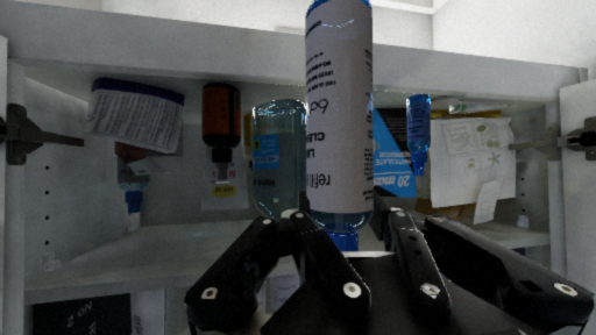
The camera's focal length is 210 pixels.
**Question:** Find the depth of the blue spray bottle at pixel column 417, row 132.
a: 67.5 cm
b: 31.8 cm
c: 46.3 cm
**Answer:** b: 31.8 cm

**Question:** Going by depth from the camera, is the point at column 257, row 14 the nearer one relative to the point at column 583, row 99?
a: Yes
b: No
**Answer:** b: No

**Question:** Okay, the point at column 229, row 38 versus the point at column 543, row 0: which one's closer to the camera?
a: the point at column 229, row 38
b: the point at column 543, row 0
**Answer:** a: the point at column 229, row 38

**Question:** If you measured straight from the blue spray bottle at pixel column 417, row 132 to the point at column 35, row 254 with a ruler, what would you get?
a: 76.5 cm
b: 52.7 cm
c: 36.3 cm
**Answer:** b: 52.7 cm

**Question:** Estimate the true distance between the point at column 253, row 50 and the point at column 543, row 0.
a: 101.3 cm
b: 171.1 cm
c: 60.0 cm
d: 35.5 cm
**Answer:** c: 60.0 cm

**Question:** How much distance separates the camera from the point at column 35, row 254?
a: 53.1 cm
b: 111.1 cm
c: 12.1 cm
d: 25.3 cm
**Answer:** d: 25.3 cm

